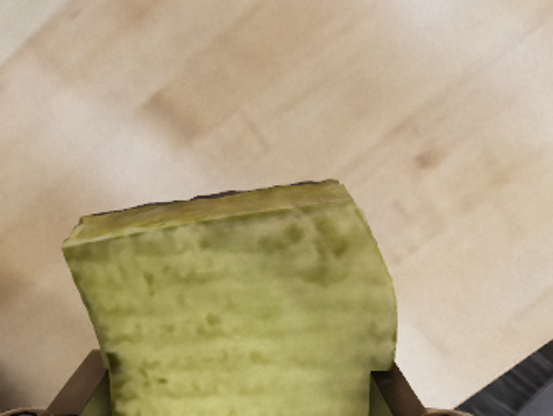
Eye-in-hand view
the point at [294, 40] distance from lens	9.4 inches
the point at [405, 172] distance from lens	10.2 inches
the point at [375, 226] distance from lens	10.4 inches
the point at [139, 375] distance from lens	5.2 inches
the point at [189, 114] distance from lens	9.7 inches
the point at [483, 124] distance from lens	9.9 inches
